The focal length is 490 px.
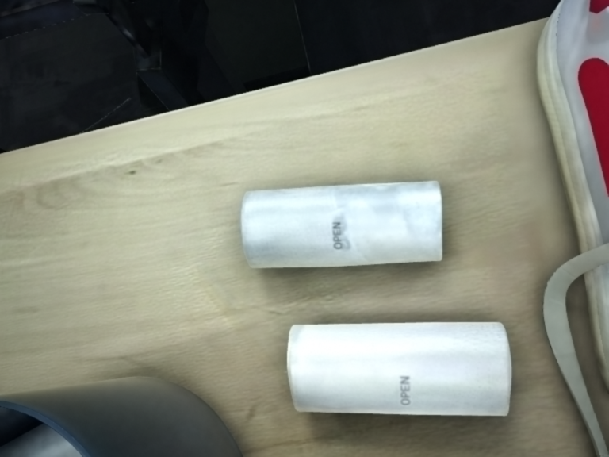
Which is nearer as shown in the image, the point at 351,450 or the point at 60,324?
the point at 351,450

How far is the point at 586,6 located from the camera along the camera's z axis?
0.583 feet

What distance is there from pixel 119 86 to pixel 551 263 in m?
1.276

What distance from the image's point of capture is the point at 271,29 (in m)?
1.010

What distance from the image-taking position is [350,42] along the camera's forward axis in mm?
1196

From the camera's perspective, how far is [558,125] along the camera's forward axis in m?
0.208

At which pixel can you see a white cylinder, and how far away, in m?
[318,353], 0.181 m

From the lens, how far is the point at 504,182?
0.713 ft

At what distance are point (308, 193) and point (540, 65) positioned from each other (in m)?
0.117

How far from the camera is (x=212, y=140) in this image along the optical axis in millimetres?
245

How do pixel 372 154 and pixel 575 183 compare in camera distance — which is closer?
pixel 575 183

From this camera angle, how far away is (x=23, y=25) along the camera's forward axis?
0.321 m

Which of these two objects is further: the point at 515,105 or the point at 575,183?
the point at 515,105

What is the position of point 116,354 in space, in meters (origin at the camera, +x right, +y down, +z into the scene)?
(-0.087, 0.058, 0.230)

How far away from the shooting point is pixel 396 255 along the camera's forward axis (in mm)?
195

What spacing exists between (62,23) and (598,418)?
1529mm

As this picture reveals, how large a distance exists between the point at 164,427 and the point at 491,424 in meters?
0.127

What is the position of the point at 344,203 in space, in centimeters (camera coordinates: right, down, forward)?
(1.6, -1.0, 19.5)
